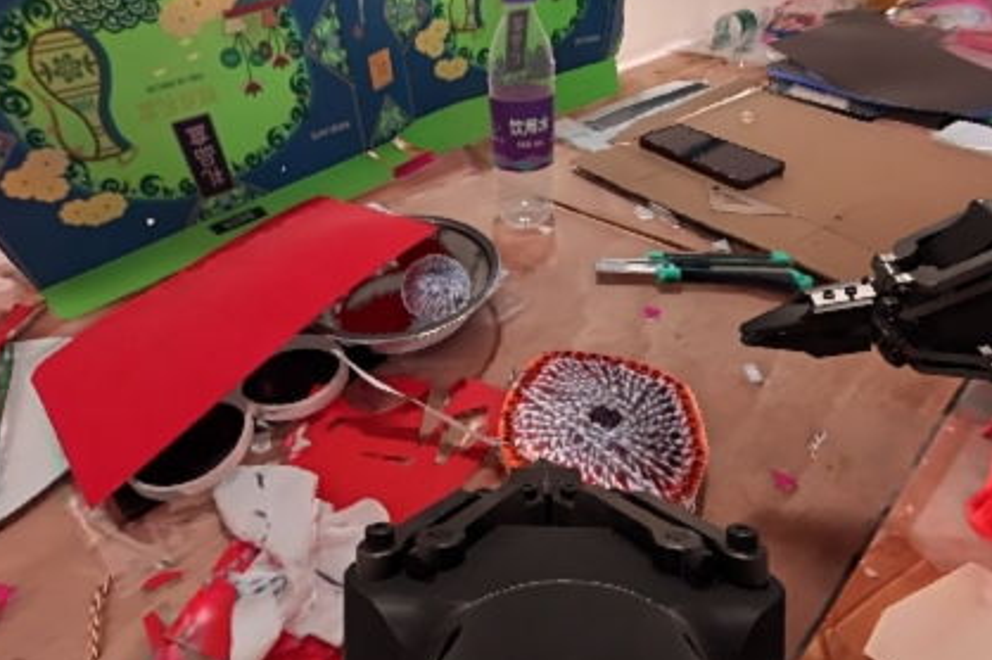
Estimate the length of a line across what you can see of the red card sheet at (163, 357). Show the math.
Actual size ≈ 29.1 cm
Opposite edges: (59, 442), (352, 204)
Apparent size = √((352 - 59)² + (442 - 204)²) = 377 px
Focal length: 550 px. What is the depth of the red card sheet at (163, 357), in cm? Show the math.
Depth = focal length · actual size / apparent size = 550 · 29.1 / 377 = 42.5 cm
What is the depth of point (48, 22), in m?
0.427
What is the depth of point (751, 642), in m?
0.103
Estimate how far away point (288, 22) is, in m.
0.551
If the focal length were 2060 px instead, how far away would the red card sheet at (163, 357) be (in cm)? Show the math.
Depth = focal length · actual size / apparent size = 2060 · 29.1 / 377 = 159.0 cm
